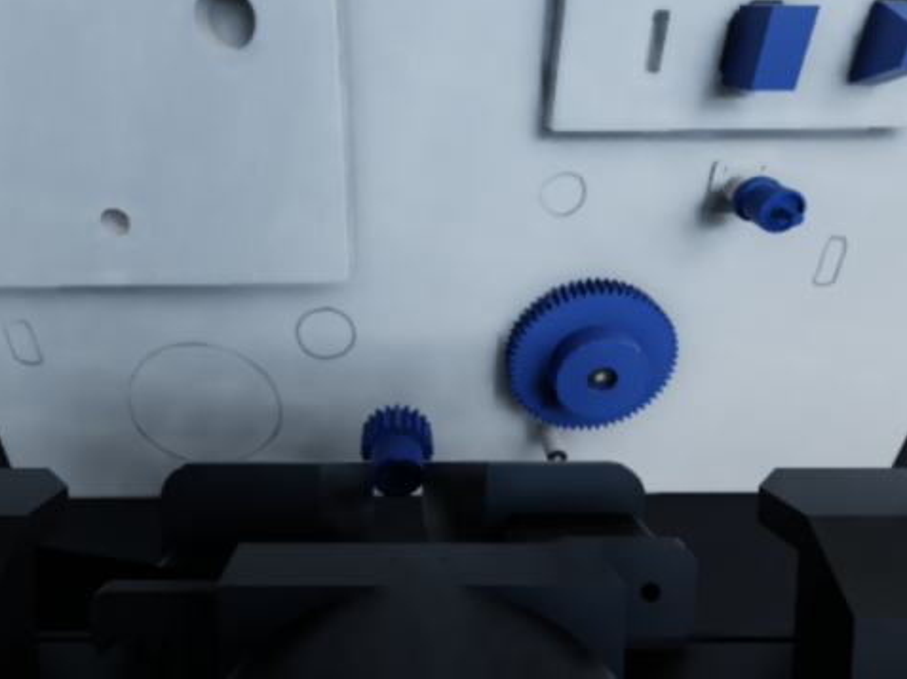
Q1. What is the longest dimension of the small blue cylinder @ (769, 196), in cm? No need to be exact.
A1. Around 2 centimetres, longest side.

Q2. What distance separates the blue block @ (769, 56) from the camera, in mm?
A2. About 153 millimetres from the camera.

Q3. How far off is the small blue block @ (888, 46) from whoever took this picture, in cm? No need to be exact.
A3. 16 centimetres or so.

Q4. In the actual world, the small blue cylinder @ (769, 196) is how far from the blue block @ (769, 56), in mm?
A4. Looks like 40 millimetres.

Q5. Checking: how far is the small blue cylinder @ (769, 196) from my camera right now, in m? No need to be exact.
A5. The camera is 0.17 metres from the small blue cylinder @ (769, 196).

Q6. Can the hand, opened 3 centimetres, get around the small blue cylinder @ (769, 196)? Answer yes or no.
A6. yes

